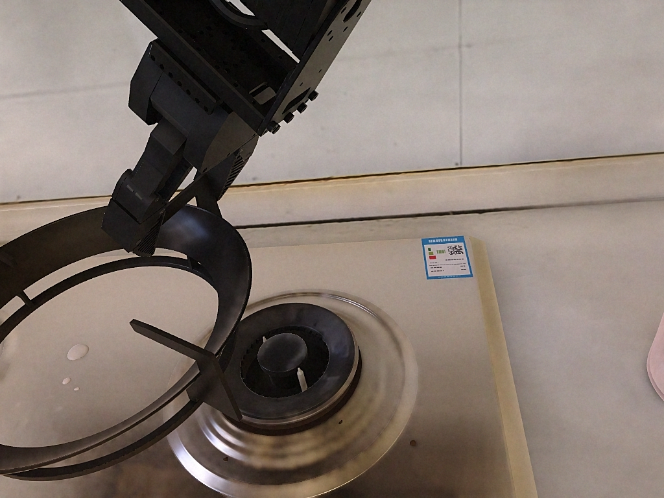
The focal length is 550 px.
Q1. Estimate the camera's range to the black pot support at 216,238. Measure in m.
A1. 0.428

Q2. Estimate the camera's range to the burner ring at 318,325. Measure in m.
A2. 0.494

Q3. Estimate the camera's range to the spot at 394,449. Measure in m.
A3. 0.419

